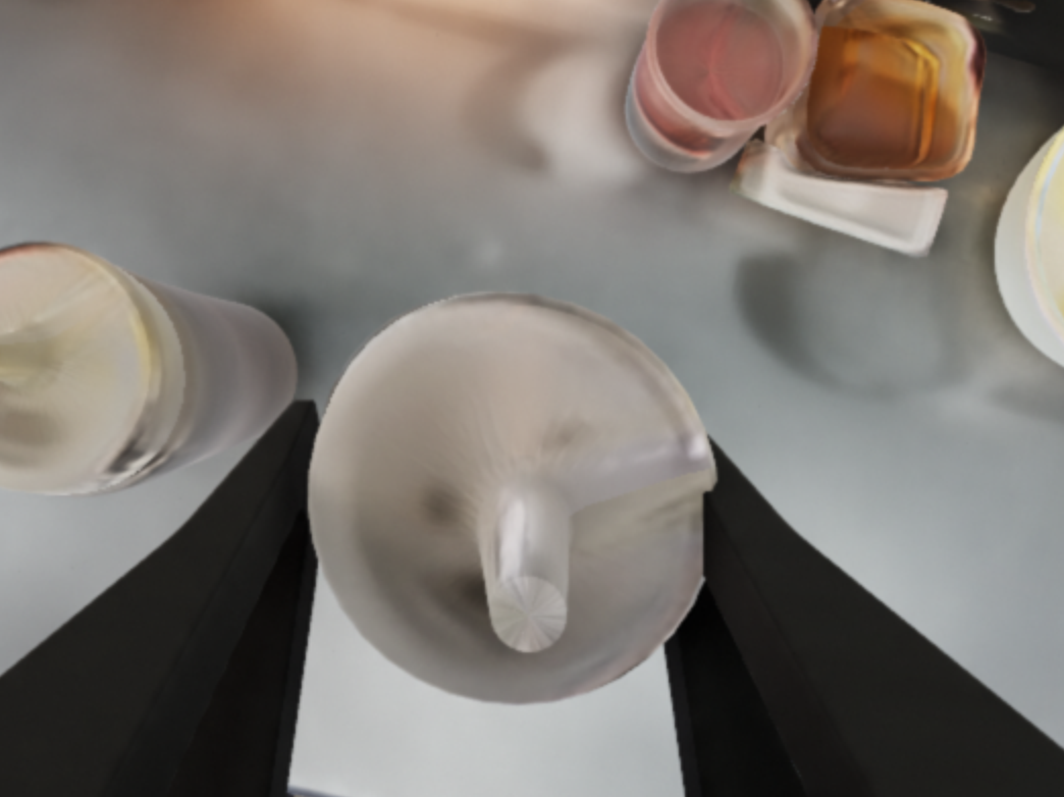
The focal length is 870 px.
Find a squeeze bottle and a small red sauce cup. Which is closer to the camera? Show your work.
Squeeze bottle: pixel (569, 461), depth ≈ 9.3 cm
Small red sauce cup: pixel (687, 100), depth ≈ 28.9 cm
Comparison: 9.3 < 28.9
Closer to the camera: squeeze bottle
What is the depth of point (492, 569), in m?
0.070
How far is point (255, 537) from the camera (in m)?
0.093
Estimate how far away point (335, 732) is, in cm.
32.2
